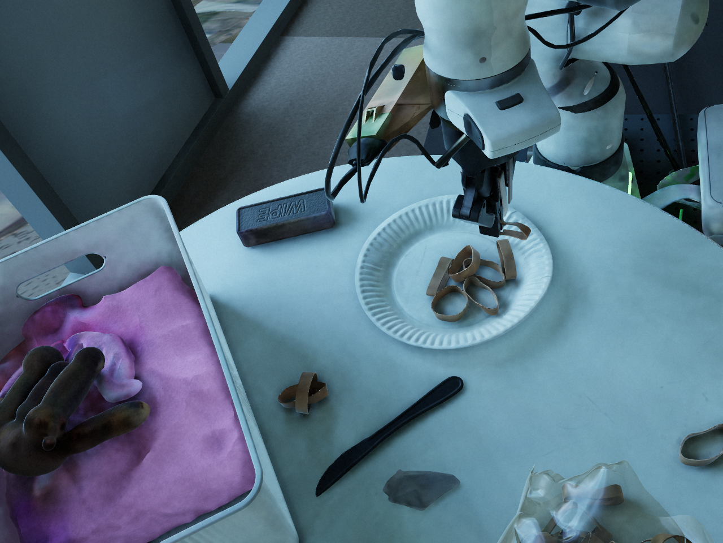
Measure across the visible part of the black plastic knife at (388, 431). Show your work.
Real size ≈ 18.1 cm
Endpoints: (317, 484), (460, 378)
Size in the image = √((460 − 317)² + (484 − 378)²) = 178 px
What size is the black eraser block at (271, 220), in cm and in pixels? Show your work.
Real size ≈ 12.8 cm
Endpoints: (236, 228), (333, 206)
Size in the image = √((333 − 236)² + (228 − 206)²) = 99 px
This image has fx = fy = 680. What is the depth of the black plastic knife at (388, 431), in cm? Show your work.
Depth = focal length × real size ÷ size in the image = 680 × 18.1 ÷ 178 = 69.1 cm
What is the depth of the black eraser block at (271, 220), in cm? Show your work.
Depth = focal length × real size ÷ size in the image = 680 × 12.8 ÷ 99 = 87.9 cm
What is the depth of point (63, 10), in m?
2.130
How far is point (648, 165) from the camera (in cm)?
109.7
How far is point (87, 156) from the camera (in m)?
2.305
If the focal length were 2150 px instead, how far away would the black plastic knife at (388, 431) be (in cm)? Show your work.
Depth = focal length × real size ÷ size in the image = 2150 × 18.1 ÷ 178 = 218.6 cm
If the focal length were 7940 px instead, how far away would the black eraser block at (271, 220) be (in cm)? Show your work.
Depth = focal length × real size ÷ size in the image = 7940 × 12.8 ÷ 99 = 1026.6 cm
